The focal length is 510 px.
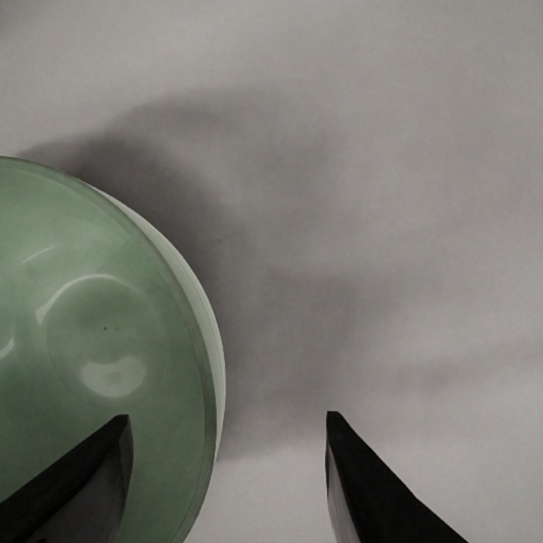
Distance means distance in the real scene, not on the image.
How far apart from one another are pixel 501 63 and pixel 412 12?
0.031m

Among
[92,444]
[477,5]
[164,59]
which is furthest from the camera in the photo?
[164,59]

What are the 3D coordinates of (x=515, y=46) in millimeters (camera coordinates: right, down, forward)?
(72, -67, 149)

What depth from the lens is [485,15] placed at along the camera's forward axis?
0.150 m

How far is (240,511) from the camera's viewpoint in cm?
19.5

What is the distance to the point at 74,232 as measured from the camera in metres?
0.185

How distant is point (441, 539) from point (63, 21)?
203 mm

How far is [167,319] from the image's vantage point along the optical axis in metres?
0.185

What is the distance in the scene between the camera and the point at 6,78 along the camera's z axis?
199mm

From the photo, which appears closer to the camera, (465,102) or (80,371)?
(465,102)

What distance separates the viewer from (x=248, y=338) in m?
0.185

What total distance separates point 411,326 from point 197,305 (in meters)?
0.076

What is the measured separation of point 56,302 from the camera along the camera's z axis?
199 mm

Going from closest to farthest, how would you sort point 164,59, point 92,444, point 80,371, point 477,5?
point 92,444, point 477,5, point 164,59, point 80,371

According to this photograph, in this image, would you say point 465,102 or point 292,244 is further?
point 292,244

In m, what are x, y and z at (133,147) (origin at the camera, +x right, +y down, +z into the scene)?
(-0.051, -0.046, 0.188)

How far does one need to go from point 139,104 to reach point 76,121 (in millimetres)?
28

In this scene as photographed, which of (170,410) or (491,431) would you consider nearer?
(491,431)

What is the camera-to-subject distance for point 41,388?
8.03 inches

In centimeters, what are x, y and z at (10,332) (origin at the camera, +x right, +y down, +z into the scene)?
(-10.4, 2.4, 20.2)

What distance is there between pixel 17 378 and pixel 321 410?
0.398 feet

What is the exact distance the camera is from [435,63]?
15.5 cm

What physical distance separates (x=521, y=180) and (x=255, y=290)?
0.093 m
